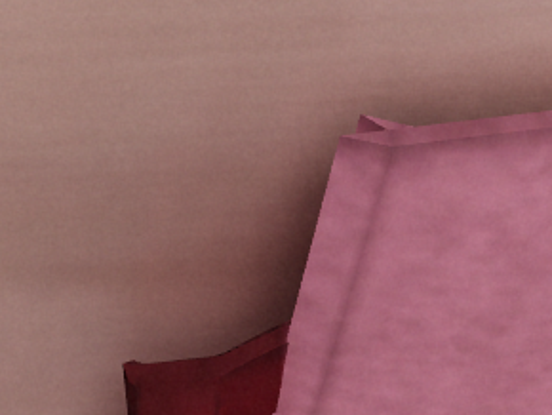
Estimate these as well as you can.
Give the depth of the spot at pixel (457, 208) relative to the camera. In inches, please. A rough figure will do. 4 inches or so.
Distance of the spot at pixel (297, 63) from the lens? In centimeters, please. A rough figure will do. It's 11 centimeters away.
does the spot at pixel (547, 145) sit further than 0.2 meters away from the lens No.
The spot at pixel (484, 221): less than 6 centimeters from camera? No.
